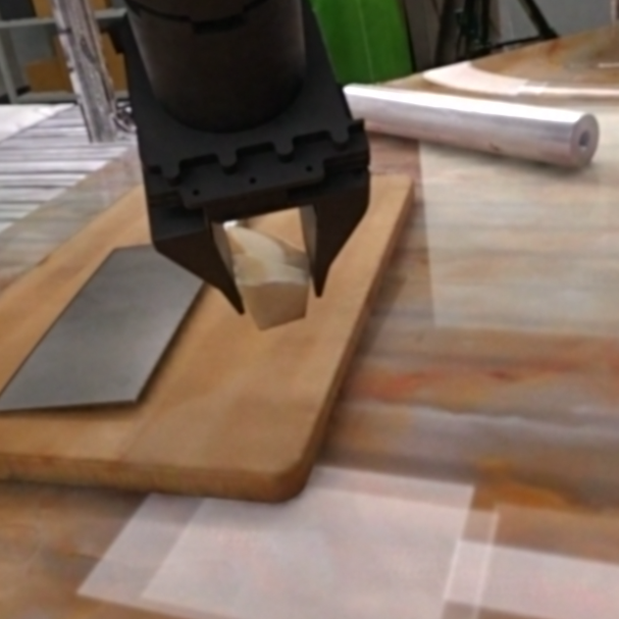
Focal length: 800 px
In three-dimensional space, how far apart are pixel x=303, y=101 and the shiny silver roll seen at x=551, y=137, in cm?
36 cm
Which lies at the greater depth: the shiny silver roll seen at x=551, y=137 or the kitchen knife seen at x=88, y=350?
the shiny silver roll
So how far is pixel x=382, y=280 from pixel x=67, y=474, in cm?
21 cm
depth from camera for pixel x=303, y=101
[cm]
28 cm
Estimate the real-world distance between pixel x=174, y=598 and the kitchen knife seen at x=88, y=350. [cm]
16 cm
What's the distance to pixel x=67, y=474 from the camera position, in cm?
36 cm
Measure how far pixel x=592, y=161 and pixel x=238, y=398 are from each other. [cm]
38 cm
